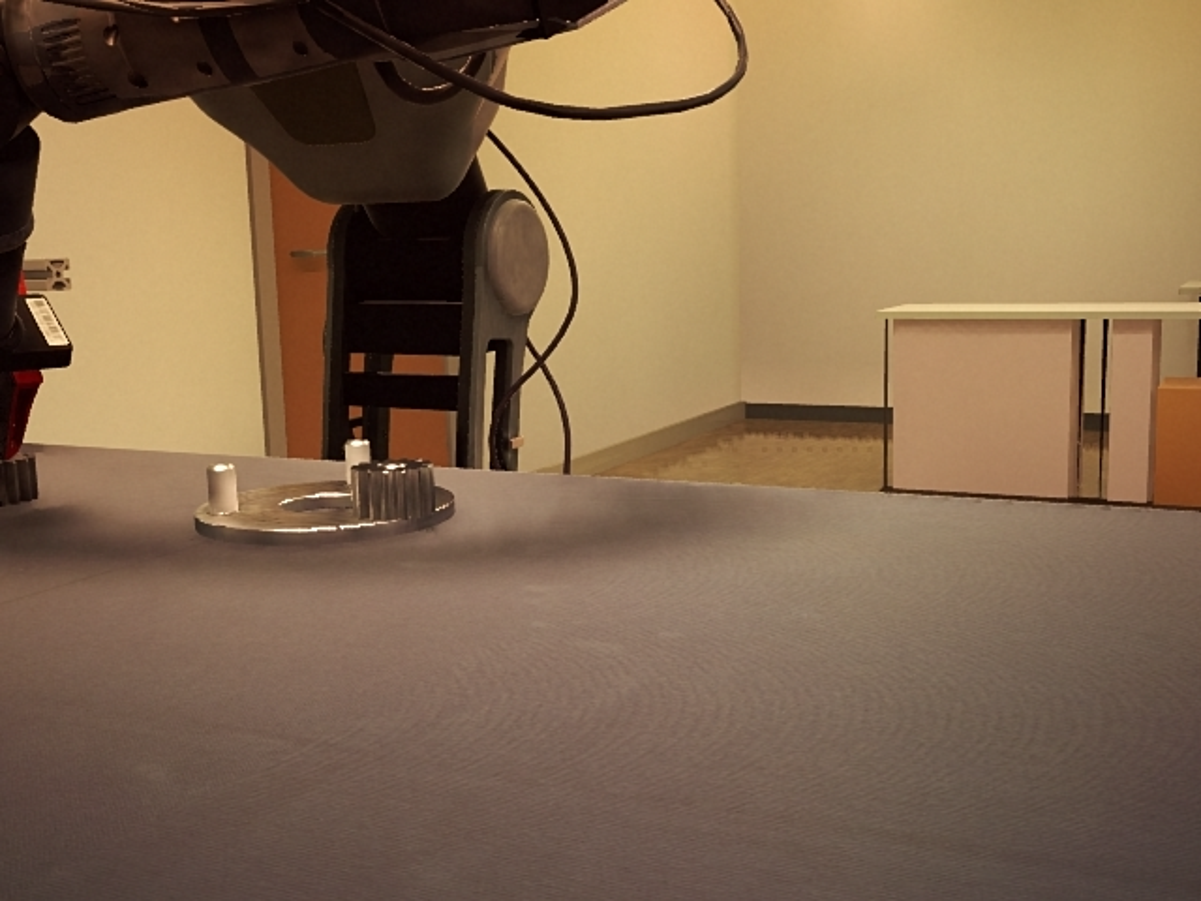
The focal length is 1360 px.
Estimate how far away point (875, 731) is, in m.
0.397
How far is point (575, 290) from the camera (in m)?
1.229
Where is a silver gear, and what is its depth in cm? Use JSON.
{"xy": [406, 490], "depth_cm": 67.7}
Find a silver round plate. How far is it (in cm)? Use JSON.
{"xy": [261, 515], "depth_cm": 70.2}
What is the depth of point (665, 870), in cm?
31.4
